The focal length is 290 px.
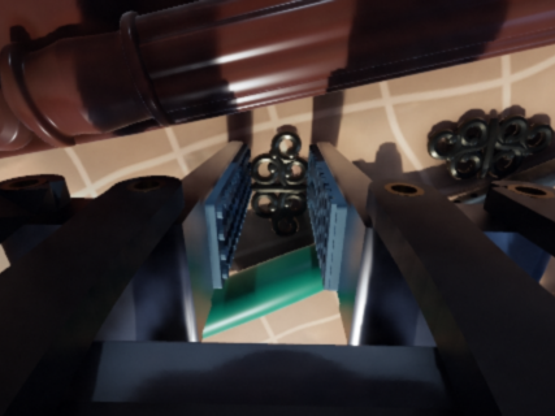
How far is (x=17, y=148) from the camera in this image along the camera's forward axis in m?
0.079

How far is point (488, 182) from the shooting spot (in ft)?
0.381

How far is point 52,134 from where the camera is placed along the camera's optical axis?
72mm

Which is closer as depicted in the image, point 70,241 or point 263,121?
point 70,241

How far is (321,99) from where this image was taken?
105mm

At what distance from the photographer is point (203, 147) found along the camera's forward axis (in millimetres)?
112

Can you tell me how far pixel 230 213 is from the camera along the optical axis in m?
0.070

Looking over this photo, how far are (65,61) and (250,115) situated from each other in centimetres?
5.7

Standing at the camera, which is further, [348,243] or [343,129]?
[343,129]

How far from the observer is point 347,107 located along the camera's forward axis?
0.105 m

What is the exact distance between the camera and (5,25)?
68 mm

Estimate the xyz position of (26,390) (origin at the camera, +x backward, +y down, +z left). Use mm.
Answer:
(-16, 10, 14)

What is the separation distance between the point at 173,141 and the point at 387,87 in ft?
0.271

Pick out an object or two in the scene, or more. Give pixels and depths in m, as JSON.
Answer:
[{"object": "dark metal ornament", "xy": [283, 208], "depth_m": 0.119}, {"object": "dark openwork ornament", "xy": [460, 147], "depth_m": 0.107}]

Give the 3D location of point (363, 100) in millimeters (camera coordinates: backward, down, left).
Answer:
(-105, -39, -31)

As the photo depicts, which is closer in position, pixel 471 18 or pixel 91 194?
pixel 471 18

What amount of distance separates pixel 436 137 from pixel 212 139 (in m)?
0.084

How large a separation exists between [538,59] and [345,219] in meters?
0.102
